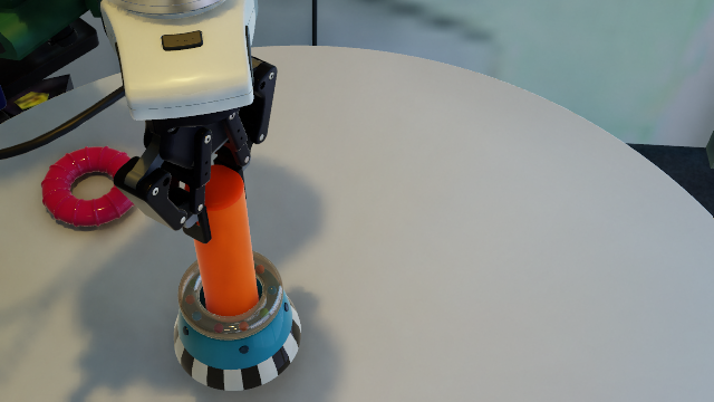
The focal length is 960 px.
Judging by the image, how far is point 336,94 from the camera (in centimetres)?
103.5

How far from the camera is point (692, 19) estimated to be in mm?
2020

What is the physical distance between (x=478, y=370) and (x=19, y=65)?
2.134 ft

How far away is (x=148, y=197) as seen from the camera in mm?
573

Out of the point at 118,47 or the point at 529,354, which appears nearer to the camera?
the point at 118,47

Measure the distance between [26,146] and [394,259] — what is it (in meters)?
0.454

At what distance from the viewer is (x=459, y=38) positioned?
2.094 metres

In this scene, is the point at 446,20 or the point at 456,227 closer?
the point at 456,227

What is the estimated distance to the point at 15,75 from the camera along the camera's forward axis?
1.106 metres

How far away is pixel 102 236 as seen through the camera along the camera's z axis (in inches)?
35.68

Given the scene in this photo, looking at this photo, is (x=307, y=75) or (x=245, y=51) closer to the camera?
(x=245, y=51)

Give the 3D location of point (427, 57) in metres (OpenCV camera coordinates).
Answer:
(0.158, -0.320, 2.142)

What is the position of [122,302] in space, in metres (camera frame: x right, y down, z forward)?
(-0.210, 0.090, 0.860)

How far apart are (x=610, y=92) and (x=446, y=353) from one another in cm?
149.6

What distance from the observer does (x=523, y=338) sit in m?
0.846

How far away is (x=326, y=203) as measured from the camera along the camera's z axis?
93.8 centimetres

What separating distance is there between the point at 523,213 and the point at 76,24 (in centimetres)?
59.7
